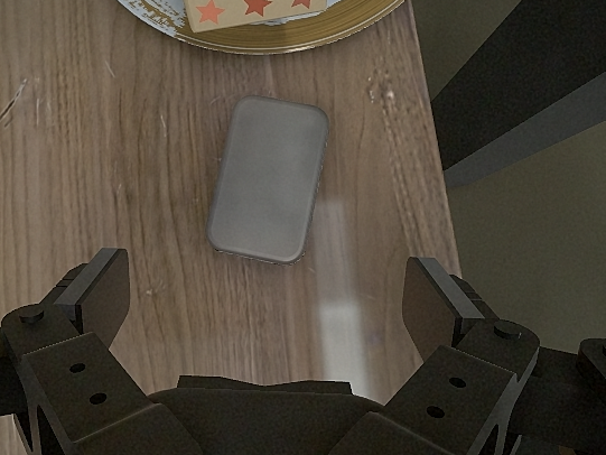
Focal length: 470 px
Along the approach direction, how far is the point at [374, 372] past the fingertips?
about 99 millimeters
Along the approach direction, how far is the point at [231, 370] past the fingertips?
about 100 millimeters
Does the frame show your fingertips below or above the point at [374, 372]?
above
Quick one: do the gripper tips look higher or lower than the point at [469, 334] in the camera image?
higher
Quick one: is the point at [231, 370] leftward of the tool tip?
yes
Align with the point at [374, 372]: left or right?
right
